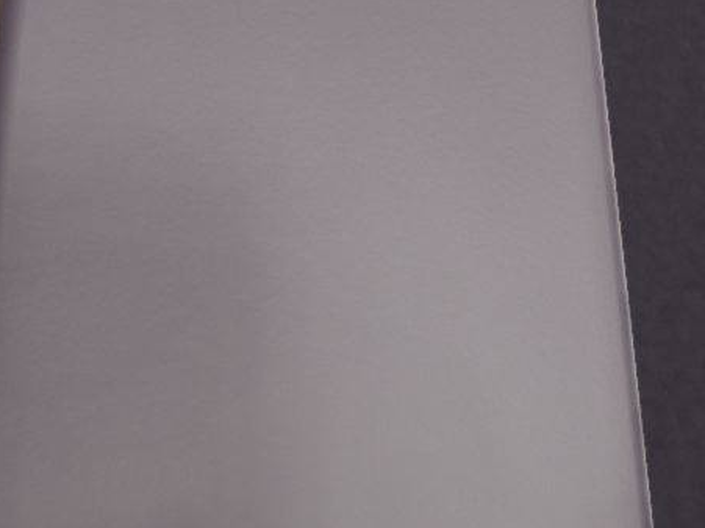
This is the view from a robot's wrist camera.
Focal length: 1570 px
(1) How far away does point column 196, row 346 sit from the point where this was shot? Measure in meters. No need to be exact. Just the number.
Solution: 0.15
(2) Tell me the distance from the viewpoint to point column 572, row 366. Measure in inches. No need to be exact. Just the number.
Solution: 7
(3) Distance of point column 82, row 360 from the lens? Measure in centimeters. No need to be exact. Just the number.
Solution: 15
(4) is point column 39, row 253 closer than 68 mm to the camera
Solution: No.
